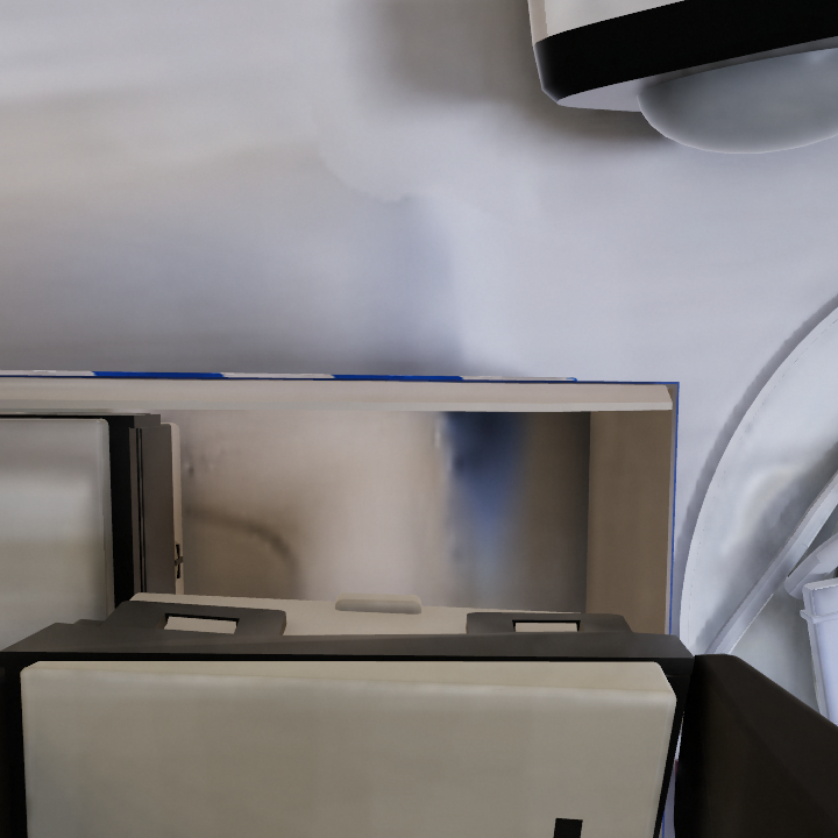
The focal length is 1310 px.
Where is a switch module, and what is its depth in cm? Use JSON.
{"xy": [490, 740], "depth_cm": 7.3}
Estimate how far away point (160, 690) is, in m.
0.074
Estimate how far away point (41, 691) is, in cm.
7.4
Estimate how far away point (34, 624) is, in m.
0.117
